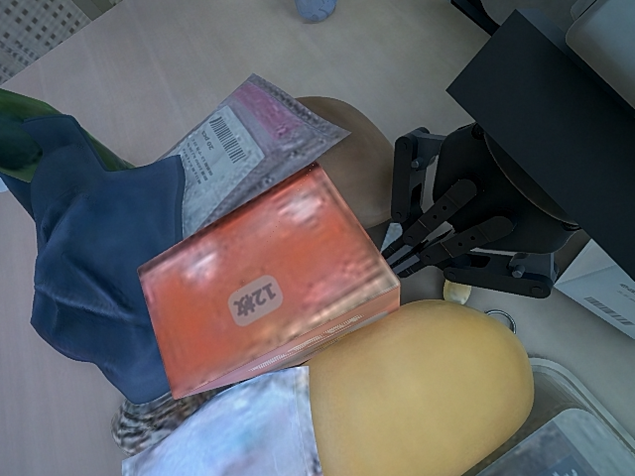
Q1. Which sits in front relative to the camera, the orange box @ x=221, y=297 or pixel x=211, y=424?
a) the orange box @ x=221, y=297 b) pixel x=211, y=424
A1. a

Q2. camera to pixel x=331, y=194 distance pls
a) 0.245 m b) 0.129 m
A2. b

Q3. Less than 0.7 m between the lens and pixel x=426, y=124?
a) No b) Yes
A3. b

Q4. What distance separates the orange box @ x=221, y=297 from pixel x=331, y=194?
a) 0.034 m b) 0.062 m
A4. b

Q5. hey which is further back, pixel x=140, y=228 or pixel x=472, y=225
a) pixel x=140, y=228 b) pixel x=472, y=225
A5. a

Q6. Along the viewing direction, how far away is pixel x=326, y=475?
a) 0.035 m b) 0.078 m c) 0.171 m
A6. c

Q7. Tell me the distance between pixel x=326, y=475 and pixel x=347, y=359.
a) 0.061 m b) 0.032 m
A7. a

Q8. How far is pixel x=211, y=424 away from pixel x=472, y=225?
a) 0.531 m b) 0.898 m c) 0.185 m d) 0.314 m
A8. c

